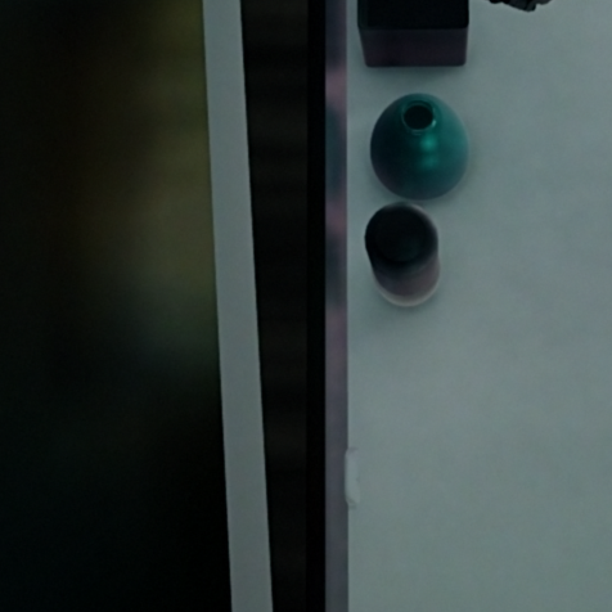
Prompt: Is the teal bottle at column 422, row 153 small enough across to fit a 40 mm opening?
Response: no

